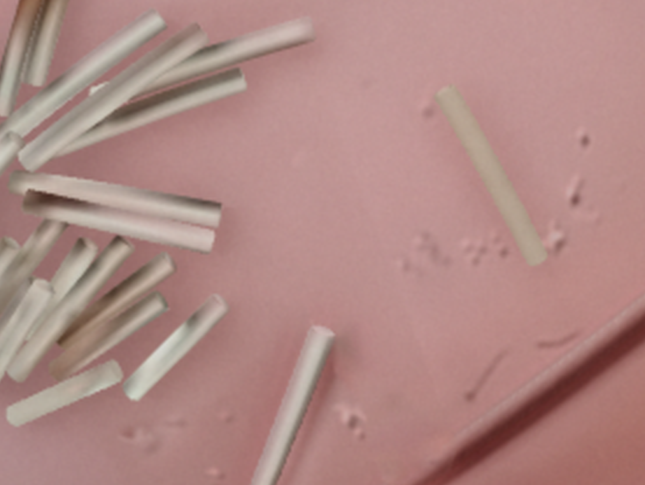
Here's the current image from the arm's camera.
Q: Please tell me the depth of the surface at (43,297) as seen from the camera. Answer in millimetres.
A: 125 mm
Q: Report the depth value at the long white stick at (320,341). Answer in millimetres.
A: 135 mm
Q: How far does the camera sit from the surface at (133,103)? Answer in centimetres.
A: 12.3 cm
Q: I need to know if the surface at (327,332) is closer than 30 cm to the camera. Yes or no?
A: yes
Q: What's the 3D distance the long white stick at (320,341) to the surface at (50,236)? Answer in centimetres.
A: 5.9 cm
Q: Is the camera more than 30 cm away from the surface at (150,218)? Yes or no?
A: no
